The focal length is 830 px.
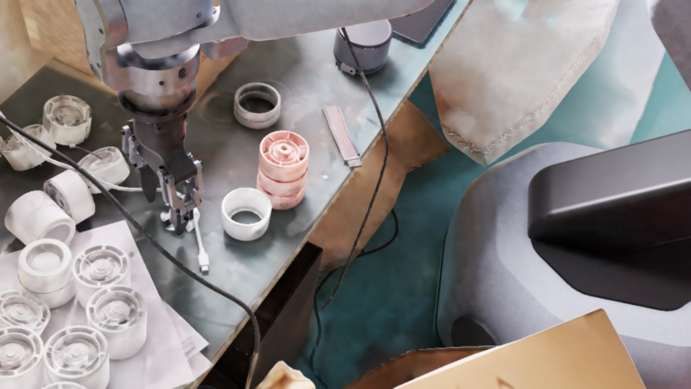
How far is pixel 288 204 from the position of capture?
942mm

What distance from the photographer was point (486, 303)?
1.390 meters

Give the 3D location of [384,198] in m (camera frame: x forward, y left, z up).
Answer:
(1.644, -0.079, -0.007)

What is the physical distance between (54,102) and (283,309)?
0.503 m

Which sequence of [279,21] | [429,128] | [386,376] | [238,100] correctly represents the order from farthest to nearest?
[429,128] → [386,376] → [238,100] → [279,21]

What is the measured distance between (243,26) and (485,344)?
0.910 m

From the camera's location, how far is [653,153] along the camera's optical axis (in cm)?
133.6

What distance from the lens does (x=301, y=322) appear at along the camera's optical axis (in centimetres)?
147.1

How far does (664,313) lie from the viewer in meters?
1.340

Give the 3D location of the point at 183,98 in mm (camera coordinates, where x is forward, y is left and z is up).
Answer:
(739, 145, 85)

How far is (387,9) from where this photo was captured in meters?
0.613

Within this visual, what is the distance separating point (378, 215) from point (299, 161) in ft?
2.357

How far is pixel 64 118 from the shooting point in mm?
950

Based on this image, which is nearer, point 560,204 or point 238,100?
point 238,100

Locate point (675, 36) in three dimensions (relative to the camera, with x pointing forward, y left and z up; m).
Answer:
(1.056, -0.421, 0.202)

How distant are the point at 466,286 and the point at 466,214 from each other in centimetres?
16.9

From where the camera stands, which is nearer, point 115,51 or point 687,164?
point 115,51

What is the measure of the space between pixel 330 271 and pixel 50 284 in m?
0.948

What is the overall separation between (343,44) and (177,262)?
1.311 feet

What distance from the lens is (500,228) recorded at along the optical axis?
4.684 feet

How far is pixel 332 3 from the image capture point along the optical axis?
614 mm

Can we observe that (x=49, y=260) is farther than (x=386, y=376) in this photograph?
No

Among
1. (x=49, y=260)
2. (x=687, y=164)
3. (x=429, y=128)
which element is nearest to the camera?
(x=49, y=260)
